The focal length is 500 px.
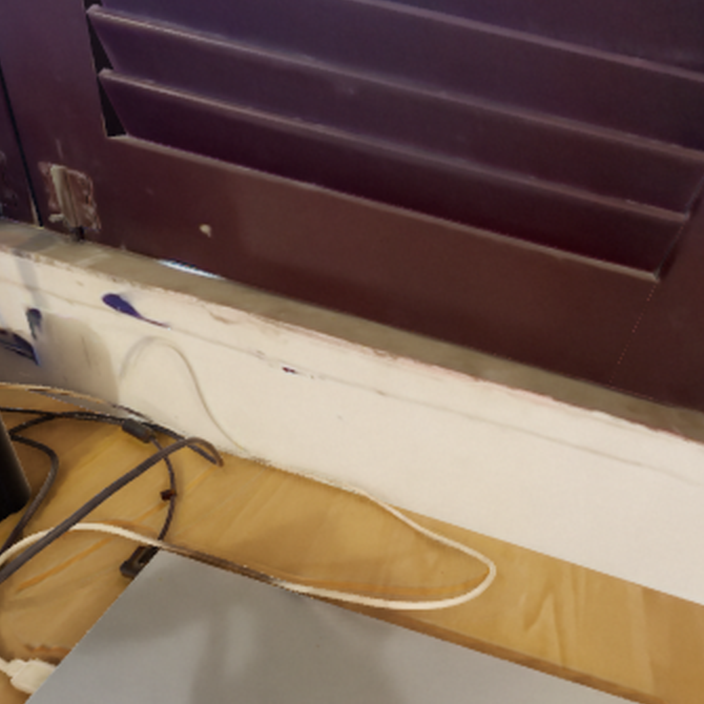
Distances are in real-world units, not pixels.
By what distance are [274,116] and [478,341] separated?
0.210m

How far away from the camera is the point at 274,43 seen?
14.97 inches

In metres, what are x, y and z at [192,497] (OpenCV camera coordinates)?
(-0.120, 0.131, 0.429)

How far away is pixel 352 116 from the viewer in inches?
14.75

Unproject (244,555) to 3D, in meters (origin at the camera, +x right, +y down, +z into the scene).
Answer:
(-0.071, 0.163, 0.378)

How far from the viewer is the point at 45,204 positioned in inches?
19.38

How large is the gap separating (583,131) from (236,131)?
9.40 inches

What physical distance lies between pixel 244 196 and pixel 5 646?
332mm

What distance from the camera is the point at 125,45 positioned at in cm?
41.5

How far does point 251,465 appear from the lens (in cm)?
46.7

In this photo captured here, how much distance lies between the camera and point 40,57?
435 millimetres

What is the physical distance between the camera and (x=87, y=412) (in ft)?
1.643

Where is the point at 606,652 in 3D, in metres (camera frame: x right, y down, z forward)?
(0.193, 0.226, 0.307)

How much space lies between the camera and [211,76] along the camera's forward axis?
0.402 metres

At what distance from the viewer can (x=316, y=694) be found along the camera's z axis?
26.7 centimetres
